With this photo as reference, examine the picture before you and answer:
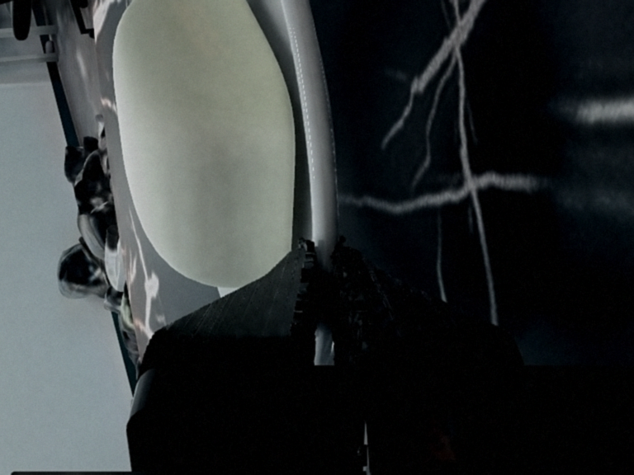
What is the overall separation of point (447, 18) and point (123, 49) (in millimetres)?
80

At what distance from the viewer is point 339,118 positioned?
0.927 feet

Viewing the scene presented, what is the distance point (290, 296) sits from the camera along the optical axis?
0.149m

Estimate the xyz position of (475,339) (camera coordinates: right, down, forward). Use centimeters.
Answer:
(2.1, 1.4, 12.4)

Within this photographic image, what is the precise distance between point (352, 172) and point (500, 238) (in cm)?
8.2

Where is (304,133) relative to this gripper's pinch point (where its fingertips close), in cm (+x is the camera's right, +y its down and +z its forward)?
(-0.5, -3.2, 1.9)

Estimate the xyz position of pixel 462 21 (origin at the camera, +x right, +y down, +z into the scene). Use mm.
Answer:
(33, -48, 207)

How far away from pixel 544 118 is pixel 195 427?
0.337 feet

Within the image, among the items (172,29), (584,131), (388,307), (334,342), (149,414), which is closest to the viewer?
(149,414)

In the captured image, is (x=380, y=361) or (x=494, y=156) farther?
(x=494, y=156)

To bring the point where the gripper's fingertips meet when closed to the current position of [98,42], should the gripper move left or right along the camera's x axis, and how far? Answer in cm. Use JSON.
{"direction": "left", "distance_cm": 17.3}

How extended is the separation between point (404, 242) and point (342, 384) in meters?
0.137

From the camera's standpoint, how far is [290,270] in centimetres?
16.9

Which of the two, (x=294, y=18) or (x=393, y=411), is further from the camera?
(x=294, y=18)

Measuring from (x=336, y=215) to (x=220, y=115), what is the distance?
0.041 metres

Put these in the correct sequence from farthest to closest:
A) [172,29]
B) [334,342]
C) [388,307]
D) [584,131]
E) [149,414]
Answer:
1. [172,29]
2. [334,342]
3. [584,131]
4. [388,307]
5. [149,414]

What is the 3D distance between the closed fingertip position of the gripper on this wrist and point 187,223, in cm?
4.2

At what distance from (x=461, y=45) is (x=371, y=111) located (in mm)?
55

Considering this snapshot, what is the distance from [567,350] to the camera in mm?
187

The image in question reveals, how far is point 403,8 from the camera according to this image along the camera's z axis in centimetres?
23.3

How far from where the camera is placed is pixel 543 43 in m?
0.180

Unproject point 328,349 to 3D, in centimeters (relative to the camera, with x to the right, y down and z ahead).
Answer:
(0.3, 2.5, 20.5)

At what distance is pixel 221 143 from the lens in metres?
0.208

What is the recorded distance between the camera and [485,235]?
0.211m

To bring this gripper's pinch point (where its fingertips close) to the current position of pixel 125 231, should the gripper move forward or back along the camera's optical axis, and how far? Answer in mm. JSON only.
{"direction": "forward", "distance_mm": 524}

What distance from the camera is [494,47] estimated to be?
197mm
